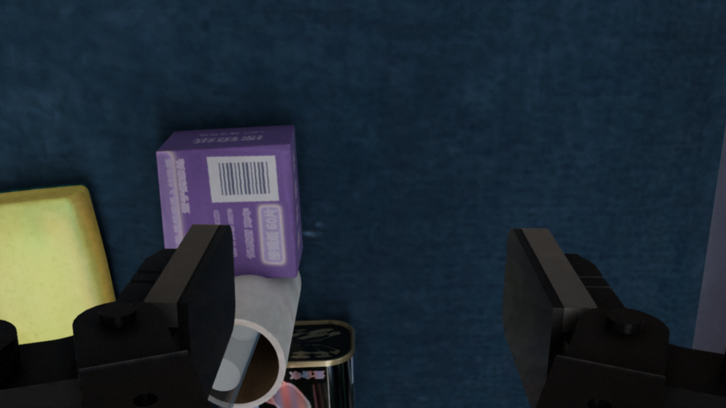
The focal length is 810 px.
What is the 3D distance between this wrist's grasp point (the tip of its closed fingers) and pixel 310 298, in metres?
0.320

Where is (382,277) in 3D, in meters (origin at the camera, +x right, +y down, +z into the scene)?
(0.011, 0.043, 0.467)

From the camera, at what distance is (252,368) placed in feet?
1.354

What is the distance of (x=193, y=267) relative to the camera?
13.1 cm

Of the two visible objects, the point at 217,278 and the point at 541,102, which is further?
the point at 541,102

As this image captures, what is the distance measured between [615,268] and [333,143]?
0.584 feet

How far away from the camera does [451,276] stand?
467mm

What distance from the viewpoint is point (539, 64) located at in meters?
0.430

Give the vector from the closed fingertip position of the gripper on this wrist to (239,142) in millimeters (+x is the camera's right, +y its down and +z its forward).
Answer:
(-63, -45, 249)

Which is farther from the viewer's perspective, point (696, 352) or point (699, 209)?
point (699, 209)

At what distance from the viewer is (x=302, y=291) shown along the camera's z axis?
46.9cm

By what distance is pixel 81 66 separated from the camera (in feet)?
1.400

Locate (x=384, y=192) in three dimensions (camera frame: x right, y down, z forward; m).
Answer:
(0.012, -0.006, 0.451)

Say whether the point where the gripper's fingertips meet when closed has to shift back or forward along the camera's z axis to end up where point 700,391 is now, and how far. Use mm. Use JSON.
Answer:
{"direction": "back", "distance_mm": 49}

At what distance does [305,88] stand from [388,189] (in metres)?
0.072

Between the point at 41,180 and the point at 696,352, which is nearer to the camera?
the point at 696,352

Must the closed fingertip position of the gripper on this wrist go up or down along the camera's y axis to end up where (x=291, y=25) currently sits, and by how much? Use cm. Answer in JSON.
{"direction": "up", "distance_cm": 10.7}

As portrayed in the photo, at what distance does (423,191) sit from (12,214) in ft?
0.709

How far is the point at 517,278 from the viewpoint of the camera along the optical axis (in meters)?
0.146

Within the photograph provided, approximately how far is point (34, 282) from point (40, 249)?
0.019m

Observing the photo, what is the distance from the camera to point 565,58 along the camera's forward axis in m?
0.430

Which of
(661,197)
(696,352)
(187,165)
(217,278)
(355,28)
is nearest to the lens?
(696,352)

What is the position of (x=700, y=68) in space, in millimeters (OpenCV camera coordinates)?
(180, -72, 432)

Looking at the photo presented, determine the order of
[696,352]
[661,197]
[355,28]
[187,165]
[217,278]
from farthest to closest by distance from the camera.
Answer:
[661,197] > [355,28] > [187,165] > [217,278] > [696,352]

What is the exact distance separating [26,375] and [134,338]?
15 millimetres

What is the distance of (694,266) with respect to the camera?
0.468 m

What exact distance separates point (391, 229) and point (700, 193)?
174mm
